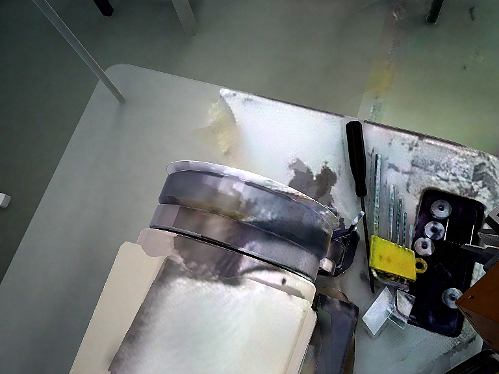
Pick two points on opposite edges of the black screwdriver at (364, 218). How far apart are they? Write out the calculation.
Physical span ≈ 20.6 cm
Endpoints: (352, 120), (374, 293)
Apparent span = √((374 - 352)² + (293 - 120)²) = 174 px
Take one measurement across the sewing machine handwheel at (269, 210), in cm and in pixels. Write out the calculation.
Physical span ≈ 11.6 cm
Endpoints: (168, 175), (332, 232)
Apparent span = √((332 - 168)² + (232 - 175)²) = 174 px
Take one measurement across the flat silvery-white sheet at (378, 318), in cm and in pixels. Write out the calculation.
Physical span ≈ 3.7 cm
Endpoints: (367, 326), (395, 307)
Apparent span = √((395 - 367)² + (326 - 307)²) = 34 px
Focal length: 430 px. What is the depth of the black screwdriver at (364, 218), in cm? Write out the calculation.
Distance = focal length · physical span / apparent span = 430 · 20.6 / 174 = 50.9 cm
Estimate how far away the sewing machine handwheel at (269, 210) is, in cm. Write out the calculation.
Distance = focal length · physical span / apparent span = 430 · 11.6 / 174 = 28.7 cm
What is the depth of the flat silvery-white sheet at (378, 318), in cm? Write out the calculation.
Distance = focal length · physical span / apparent span = 430 · 3.7 / 34 = 46.8 cm
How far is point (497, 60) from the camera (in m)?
1.405
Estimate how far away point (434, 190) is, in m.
0.513
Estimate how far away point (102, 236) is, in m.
0.553
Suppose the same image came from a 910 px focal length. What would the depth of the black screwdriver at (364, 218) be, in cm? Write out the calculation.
Distance = focal length · physical span / apparent span = 910 · 20.6 / 174 = 107.7 cm
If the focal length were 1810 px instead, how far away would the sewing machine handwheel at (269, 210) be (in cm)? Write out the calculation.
Distance = focal length · physical span / apparent span = 1810 · 11.6 / 174 = 120.7 cm
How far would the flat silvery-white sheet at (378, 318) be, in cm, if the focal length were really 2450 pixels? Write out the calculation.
Distance = focal length · physical span / apparent span = 2450 · 3.7 / 34 = 266.6 cm
